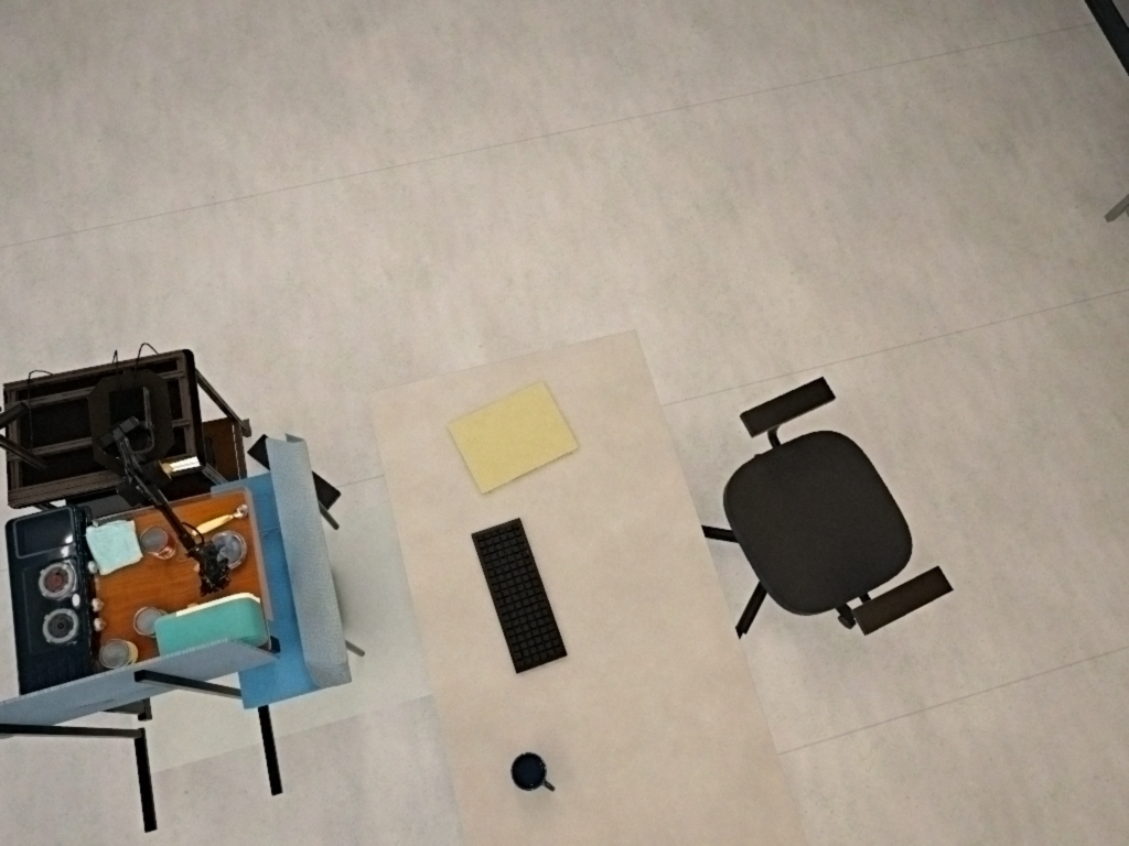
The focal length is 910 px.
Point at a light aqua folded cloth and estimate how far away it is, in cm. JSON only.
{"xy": [111, 551], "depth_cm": 224.5}
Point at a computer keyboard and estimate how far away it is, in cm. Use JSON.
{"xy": [523, 596], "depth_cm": 221.3}
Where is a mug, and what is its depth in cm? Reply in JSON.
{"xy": [523, 768], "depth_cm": 209.4}
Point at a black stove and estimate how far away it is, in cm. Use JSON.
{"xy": [51, 615], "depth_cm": 215.1}
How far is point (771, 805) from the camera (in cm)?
209.6
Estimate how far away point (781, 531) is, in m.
2.564
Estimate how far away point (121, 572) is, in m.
2.240
